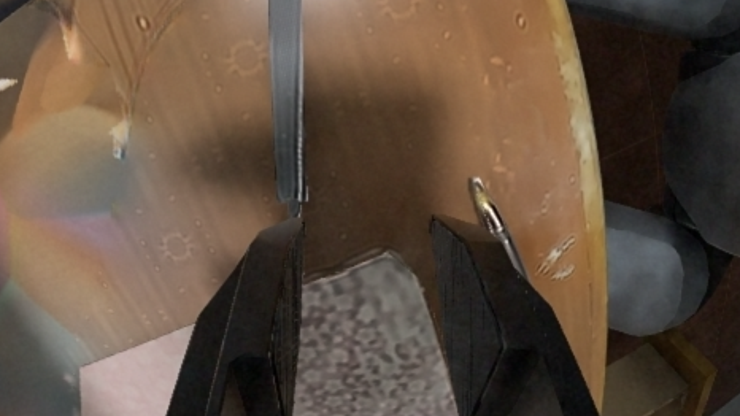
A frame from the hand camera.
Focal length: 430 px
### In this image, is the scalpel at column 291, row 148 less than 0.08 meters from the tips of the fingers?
Yes

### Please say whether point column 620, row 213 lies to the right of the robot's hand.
Yes

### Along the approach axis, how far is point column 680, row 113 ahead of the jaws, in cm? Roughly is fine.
13 centimeters

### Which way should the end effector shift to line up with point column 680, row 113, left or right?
Right

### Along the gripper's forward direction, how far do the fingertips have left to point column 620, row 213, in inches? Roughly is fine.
6 inches

